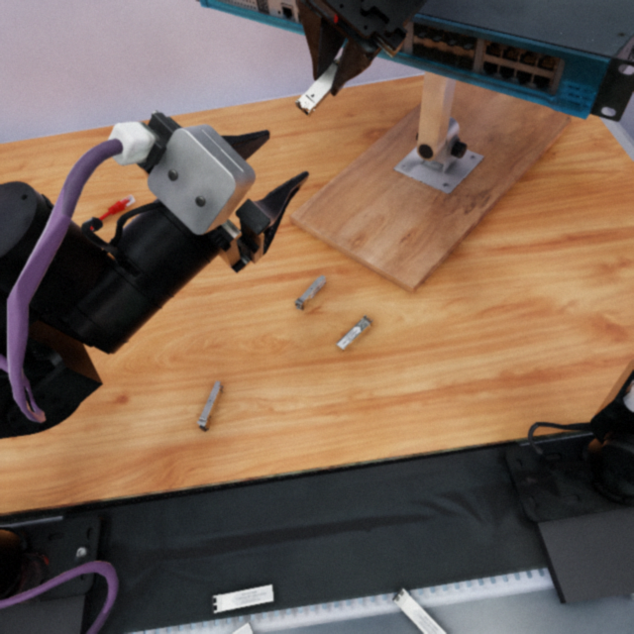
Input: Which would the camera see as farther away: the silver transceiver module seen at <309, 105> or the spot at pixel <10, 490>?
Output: Looking at the silver transceiver module seen at <309, 105> and the spot at pixel <10, 490>, the one further back is the spot at pixel <10, 490>.
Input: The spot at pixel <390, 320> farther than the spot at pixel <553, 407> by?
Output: Behind the spot at pixel <553, 407>, at a greater camera distance, sits the spot at pixel <390, 320>, by 8.3 cm.
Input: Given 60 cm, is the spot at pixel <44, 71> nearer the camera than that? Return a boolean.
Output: False
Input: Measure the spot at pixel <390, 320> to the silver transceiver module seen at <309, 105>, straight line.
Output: Taking depth into account, the spot at pixel <390, 320> and the silver transceiver module seen at <309, 105> are 29.5 cm apart.
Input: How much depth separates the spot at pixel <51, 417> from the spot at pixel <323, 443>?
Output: In this image, the spot at pixel <323, 443> is behind the spot at pixel <51, 417> by roughly 20.5 cm.
